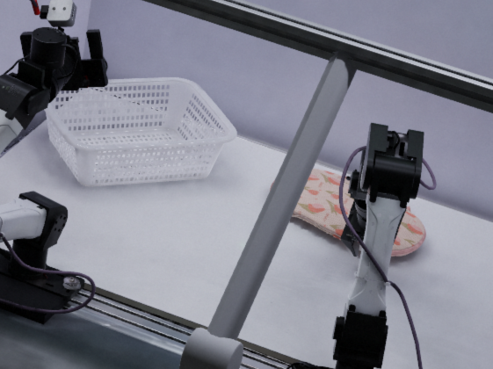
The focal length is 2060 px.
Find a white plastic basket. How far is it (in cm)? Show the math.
Pixel: (177, 91)
Endpoints: (49, 136), (231, 123)
Size in pixels = √((231 − 49)² + (136 − 123)²) = 182 px
True size ≈ 35.9 cm
Depth = focal length × true size ÷ size in pixels = 2060 × 35.9 ÷ 182 = 406.3 cm
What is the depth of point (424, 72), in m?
2.442
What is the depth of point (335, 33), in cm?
249.1
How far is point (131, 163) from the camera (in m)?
3.951
